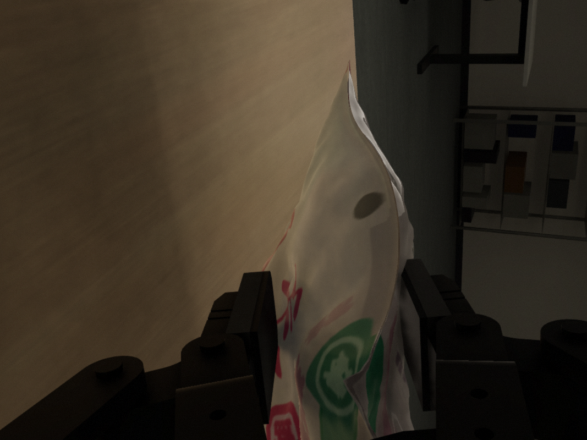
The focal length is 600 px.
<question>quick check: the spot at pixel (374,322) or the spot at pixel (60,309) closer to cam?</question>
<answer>the spot at pixel (374,322)</answer>
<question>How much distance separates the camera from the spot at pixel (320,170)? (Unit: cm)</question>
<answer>17.3 cm</answer>
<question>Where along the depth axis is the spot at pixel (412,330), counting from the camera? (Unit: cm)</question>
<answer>13.2 cm</answer>
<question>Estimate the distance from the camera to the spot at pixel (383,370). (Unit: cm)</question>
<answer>10.8 cm</answer>
